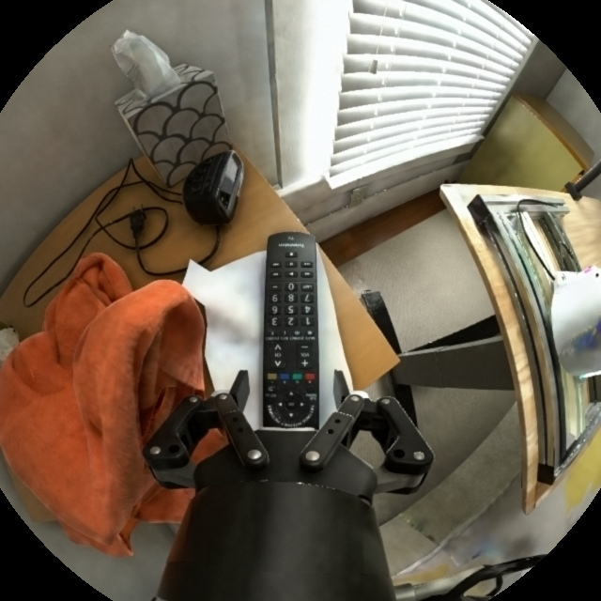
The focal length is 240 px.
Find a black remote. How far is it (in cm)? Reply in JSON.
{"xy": [296, 306], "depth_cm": 21.3}
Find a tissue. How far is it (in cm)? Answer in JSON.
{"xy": [156, 66], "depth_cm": 14.1}
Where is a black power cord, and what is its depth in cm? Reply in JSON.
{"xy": [135, 227], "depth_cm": 25.4}
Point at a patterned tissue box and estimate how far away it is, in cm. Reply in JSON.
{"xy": [195, 137], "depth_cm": 24.8}
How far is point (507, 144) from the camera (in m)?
0.71
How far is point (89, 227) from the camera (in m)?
0.28
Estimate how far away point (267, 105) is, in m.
0.37
